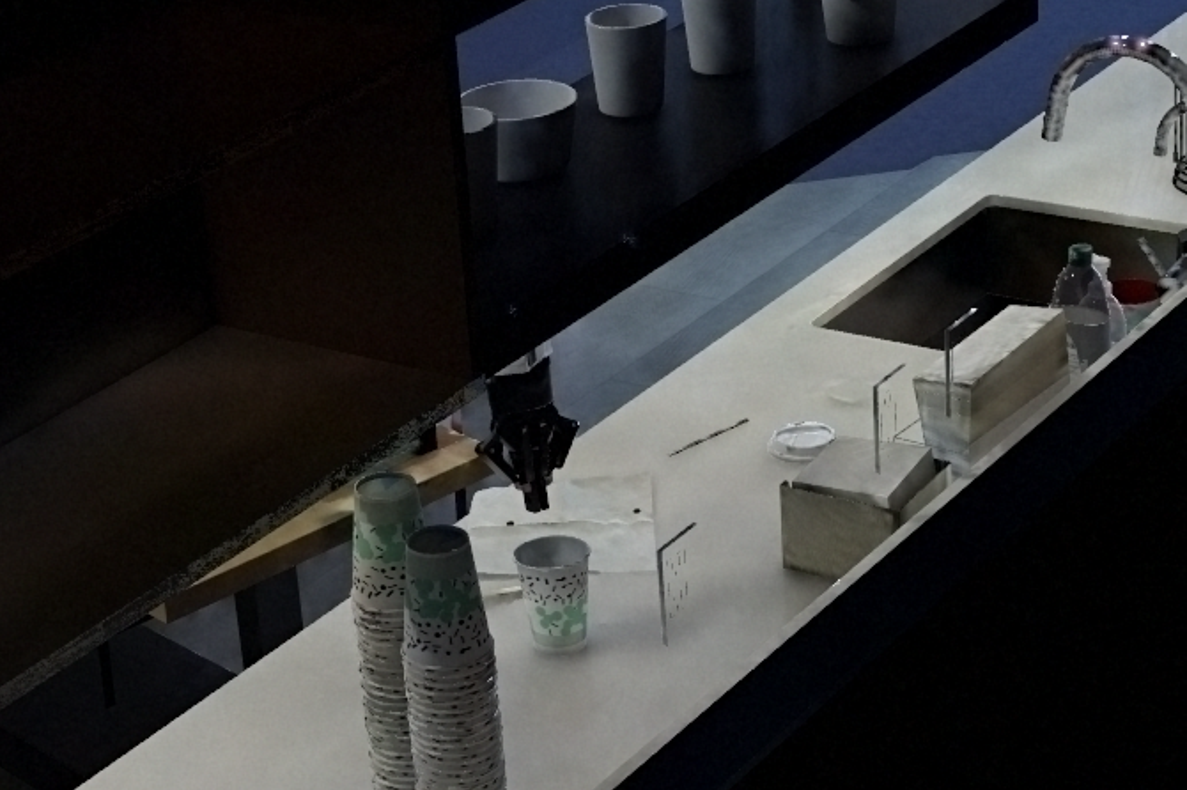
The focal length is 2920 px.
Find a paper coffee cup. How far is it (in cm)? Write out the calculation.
Location: (551, 581)
Opposite edges: (551, 534), (551, 654)
Apparent span = 654 - 534 = 120 px
Physical span: about 13.9 cm
Distance = focal length * physical span / apparent span = 2920 * 13.9 / 120 = 338.2 cm
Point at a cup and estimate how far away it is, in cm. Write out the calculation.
Location: (636, 82)
Opposite edges: (625, 3), (625, 116)
Apparent span = 116 - 3 = 113 px
Physical span: about 12.4 cm
Distance = focal length * physical span / apparent span = 2920 * 12.4 / 113 = 320.4 cm
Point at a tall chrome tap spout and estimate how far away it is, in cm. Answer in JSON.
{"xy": [1055, 98], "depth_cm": 404.0}
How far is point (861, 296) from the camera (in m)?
4.25
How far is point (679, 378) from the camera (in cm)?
402.1
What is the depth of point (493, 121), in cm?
274.1
